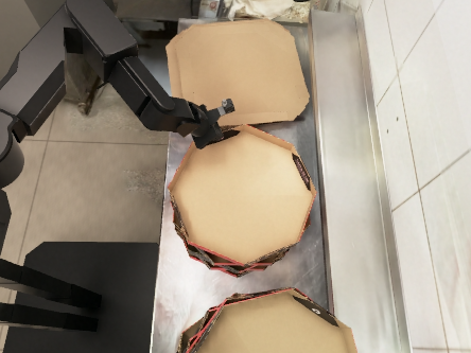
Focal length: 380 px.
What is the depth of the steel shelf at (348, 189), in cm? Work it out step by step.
True size ≈ 18.6 cm
Endpoints: (321, 194), (387, 184)
Apparent size = √((387 − 321)² + (194 − 184)²) = 67 px
Depth = focal length × true size / apparent size = 380 × 18.6 / 67 = 105.5 cm
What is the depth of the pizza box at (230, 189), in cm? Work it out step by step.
True size ≈ 36.6 cm
Endpoints: (178, 167), (306, 221)
Apparent size = √((306 − 178)² + (221 − 167)²) = 139 px
Depth = focal length × true size / apparent size = 380 × 36.6 / 139 = 100.1 cm
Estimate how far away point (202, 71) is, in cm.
132.7
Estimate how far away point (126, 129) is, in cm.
223.0
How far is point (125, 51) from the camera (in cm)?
82.1
